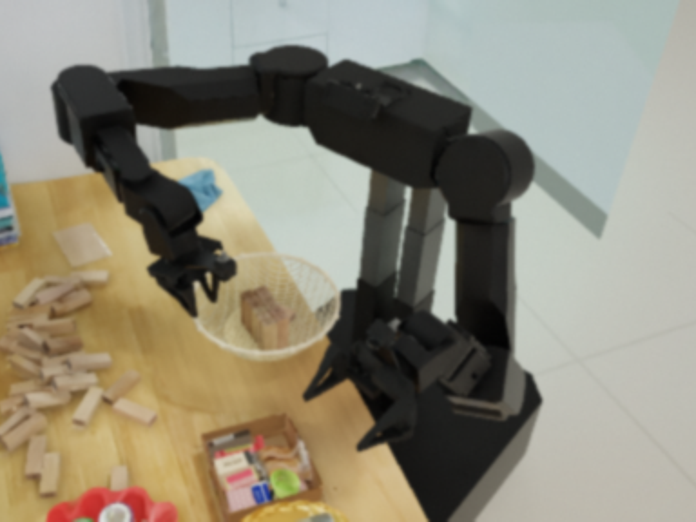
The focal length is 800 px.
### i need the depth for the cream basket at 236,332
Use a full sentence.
The cream basket at 236,332 is at a depth of 52.8 inches.

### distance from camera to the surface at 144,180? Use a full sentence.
The surface at 144,180 appears at a camera distance of 44.4 inches.

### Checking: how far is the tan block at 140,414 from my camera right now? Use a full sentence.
The depth of the tan block at 140,414 is 46.6 inches.

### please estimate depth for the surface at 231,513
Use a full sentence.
The distance from the camera to the surface at 231,513 is 41.0 inches.

